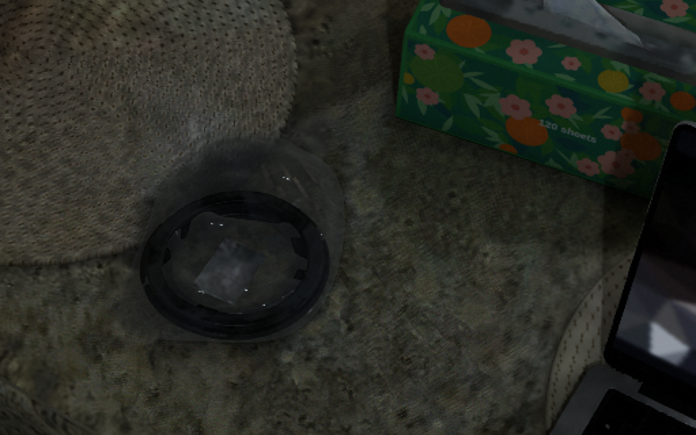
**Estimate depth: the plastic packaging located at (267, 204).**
around 1.53 m

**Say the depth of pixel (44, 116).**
around 1.60 m

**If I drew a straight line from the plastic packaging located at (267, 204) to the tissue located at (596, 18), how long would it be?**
around 0.27 m

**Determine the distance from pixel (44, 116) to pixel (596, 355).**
around 0.43 m

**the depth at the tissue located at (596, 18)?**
around 1.56 m

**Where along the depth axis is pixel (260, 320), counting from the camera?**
around 1.48 m

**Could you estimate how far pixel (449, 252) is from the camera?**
around 1.55 m

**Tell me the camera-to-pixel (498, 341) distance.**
around 1.51 m

